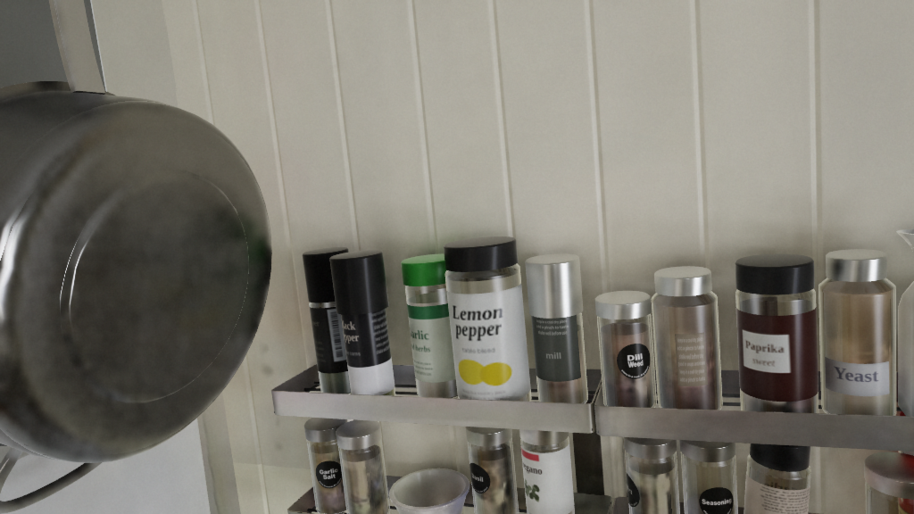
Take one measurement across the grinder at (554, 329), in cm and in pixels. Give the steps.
Physical size ≈ 4.2 cm
Endpoints: (532, 331), (582, 327)
Size in pixels = √((582 − 532)² + (331 − 327)²) = 50 px
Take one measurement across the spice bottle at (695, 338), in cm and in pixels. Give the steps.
Physical size ≈ 4.8 cm
Endpoints: (654, 340), (719, 337)
Size in pixels = √((719 − 654)² + (340 − 337)²) = 65 px
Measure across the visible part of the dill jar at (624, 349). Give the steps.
Physical size ≈ 4.2 cm
Endpoints: (599, 351), (653, 348)
Size in pixels = √((653 − 599)² + (351 − 348)²) = 54 px
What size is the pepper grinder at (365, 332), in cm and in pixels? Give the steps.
Physical size ≈ 13.2 cm
Endpoints: (355, 251), (373, 395)
Size in pixels = √((373 − 355)² + (395 − 251)²) = 145 px
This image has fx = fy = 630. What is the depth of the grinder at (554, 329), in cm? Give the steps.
Distance = focal length × physical size ÷ size in pixels = 630 × 4.2 ÷ 50 = 52.9 cm
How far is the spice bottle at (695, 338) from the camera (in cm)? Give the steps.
Distance = focal length × physical size ÷ size in pixels = 630 × 4.8 ÷ 65 = 46.5 cm
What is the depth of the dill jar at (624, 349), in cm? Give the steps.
Distance = focal length × physical size ÷ size in pixels = 630 × 4.2 ÷ 54 = 49.0 cm
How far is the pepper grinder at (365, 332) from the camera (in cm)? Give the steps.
Distance = focal length × physical size ÷ size in pixels = 630 × 13.2 ÷ 145 = 57.4 cm
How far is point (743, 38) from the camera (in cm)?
49.4
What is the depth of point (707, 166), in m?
0.518
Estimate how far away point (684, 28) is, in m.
0.507
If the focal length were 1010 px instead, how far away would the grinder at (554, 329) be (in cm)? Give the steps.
Distance = focal length × physical size ÷ size in pixels = 1010 × 4.2 ÷ 50 = 84.8 cm
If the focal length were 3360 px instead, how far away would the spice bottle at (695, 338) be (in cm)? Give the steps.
Distance = focal length × physical size ÷ size in pixels = 3360 × 4.8 ÷ 65 = 248.1 cm
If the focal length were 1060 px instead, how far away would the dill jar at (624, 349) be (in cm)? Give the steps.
Distance = focal length × physical size ÷ size in pixels = 1060 × 4.2 ÷ 54 = 82.4 cm
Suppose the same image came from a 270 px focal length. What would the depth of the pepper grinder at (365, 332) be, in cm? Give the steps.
Distance = focal length × physical size ÷ size in pixels = 270 × 13.2 ÷ 145 = 24.6 cm
